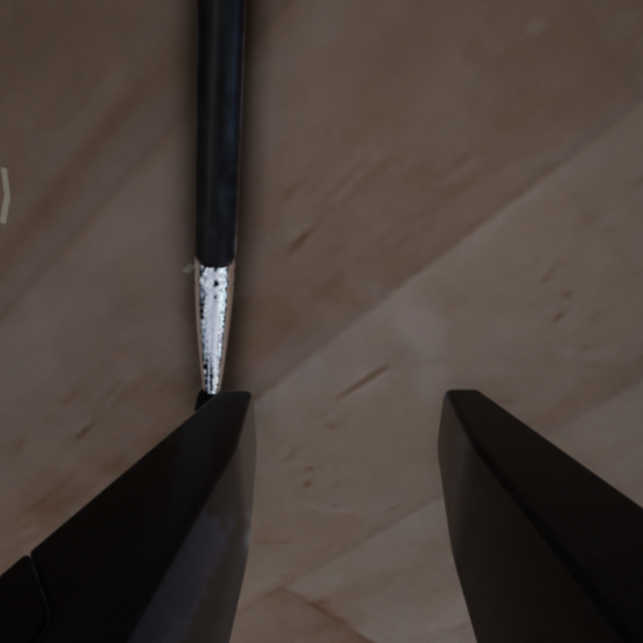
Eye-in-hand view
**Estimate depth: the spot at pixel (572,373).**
Around 5.0 inches.

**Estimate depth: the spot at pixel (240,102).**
Around 3.7 inches.

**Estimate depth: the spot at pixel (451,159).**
Around 4.0 inches.

